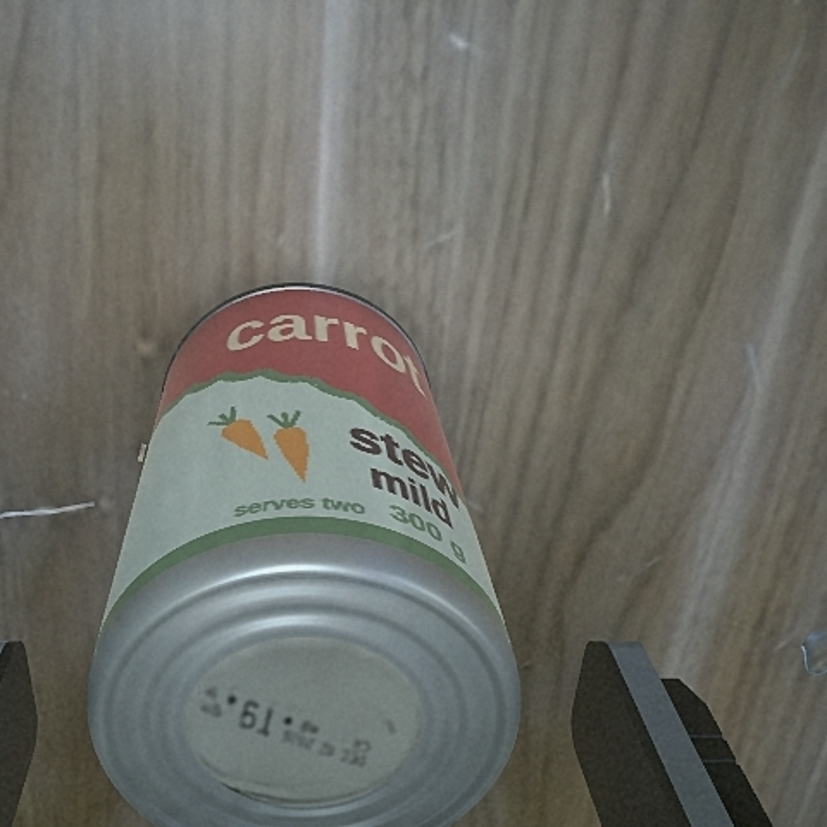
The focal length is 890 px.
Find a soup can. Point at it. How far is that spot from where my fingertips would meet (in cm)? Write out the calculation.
Where the fingertips would meet: pixel (304, 655), depth ≈ 14.4 cm
Soup can: pixel (271, 565), depth ≈ 11.6 cm
Forward = object depth − fingertip depth = 11.6 − 14.4 = -2.8 cm
Right of the fingertips ≈ -0.5 cm
Down from the fingertips ≈ -1.9 cm
Total distance = √(forward² + right² + down²) = √((-2.8)² + (-0.5)² + (-1.9)²) = 3.4 cm
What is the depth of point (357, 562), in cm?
11.7
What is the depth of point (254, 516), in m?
0.124
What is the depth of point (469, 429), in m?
0.223
